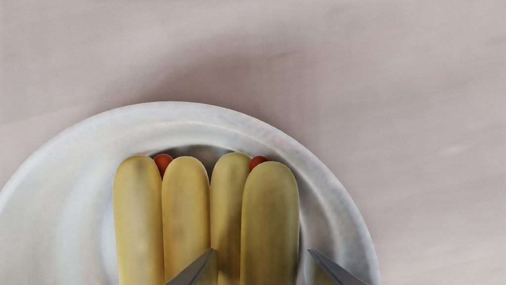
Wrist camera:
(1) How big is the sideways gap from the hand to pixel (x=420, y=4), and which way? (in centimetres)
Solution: Right 5.9 cm
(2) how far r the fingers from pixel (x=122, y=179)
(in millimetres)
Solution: 53 mm
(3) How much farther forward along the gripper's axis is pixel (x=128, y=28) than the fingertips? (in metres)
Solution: 0.060 m
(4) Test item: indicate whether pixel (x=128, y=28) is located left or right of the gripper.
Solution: Left
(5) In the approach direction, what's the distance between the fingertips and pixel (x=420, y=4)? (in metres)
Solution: 0.064 m
